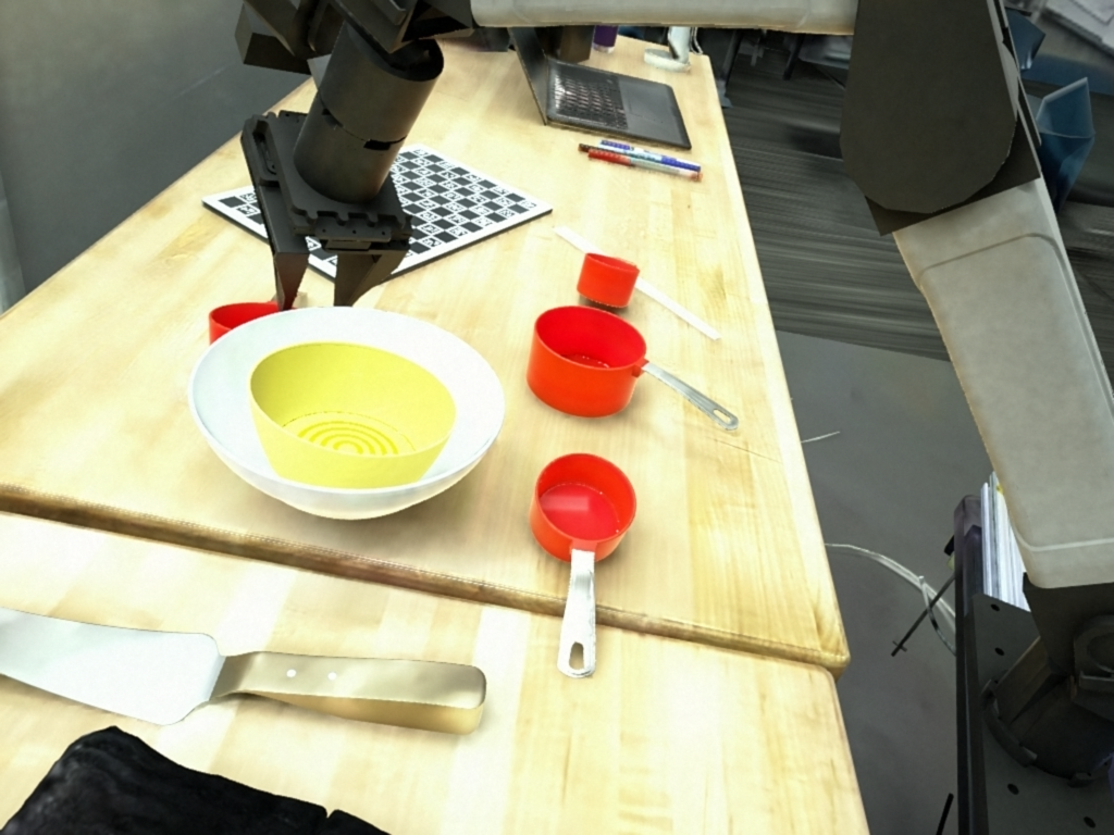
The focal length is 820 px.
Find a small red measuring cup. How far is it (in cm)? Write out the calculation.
Location: (618, 283)
Edge pixels: (580, 271), (634, 287)
Span in pixels = sqrt((634 - 580)^2 + (287 - 271)^2) = 56 px
Real span ≈ 5.1 cm
Depth = focal length * real span / span in pixels = 820 * 5.1 / 56 = 74.7 cm
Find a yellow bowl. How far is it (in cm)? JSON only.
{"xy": [338, 401], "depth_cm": 52.4}
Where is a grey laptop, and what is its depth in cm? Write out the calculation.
Location: (596, 107)
Edge pixels: (522, 68), (690, 141)
Span in pixels = sqrt((690 - 522)^2 + (141 - 68)^2) = 183 px
Real span ≈ 26.5 cm
Depth = focal length * real span / span in pixels = 820 * 26.5 / 183 = 118.7 cm
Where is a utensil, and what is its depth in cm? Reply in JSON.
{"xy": [70, 648], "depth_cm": 38.4}
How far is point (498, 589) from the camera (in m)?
0.472
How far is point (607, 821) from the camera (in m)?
0.376
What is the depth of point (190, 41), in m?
1.082
